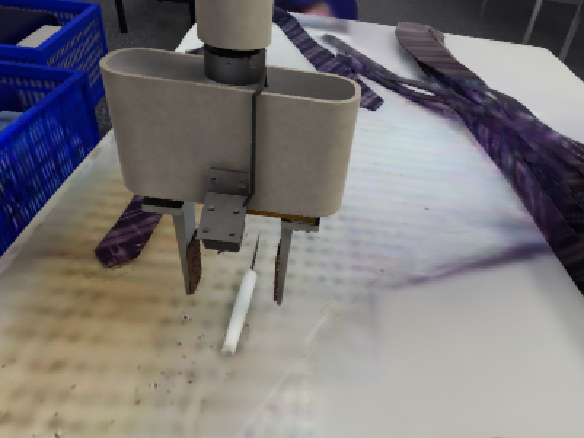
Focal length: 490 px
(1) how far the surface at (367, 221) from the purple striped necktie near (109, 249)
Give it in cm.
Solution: 27.5 cm
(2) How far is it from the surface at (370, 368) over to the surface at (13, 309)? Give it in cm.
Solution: 30.0 cm
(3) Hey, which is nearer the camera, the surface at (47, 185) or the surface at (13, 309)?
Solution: The surface at (13, 309)
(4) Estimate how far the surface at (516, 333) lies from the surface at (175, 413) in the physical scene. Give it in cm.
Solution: 30.7 cm
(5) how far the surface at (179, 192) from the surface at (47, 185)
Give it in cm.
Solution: 177.7 cm
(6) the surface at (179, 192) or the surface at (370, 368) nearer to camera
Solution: The surface at (179, 192)
